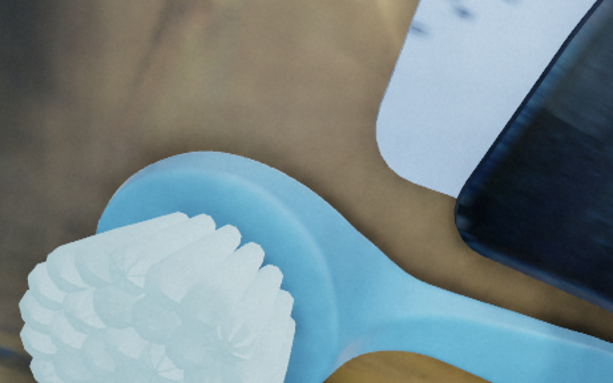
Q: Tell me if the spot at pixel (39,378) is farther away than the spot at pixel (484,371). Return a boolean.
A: False
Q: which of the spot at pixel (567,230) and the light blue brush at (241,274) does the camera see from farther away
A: spot at pixel (567,230)
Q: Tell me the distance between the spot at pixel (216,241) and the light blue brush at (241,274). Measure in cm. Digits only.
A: 0.5
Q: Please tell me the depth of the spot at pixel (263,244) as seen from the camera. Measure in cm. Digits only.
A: 6.9
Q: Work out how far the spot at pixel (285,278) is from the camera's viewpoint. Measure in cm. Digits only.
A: 7.0
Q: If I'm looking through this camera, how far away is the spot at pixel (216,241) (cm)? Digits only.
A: 6.4
